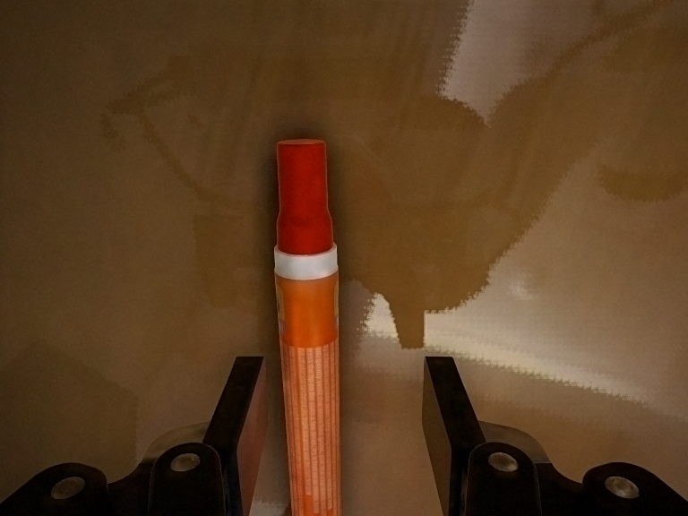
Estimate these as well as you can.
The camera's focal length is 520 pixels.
Prompt: I'd like the distance from the camera to the spot at (302, 241). Answer in millimetres.
Response: 130mm

Prompt: Between the spot at (684, 151) and the spot at (574, 301), how far is it? Answer in millimetres.
Response: 50mm

Prompt: How far into the scene is the orange marker located at (304, 390), counting from the camera? Answer in millimetres.
Response: 143mm

Prompt: Distance, the orange marker located at (304, 390) to the spot at (647, 202)? Answer in millimetres.
Response: 109mm

Prompt: Measure how far the spot at (302, 241) and the spot at (166, 175) are from each other. Answer in millimetres.
Response: 43mm

Prompt: What's the distance from my viewpoint to the spot at (647, 202)? Answer in millimetres.
Response: 146mm

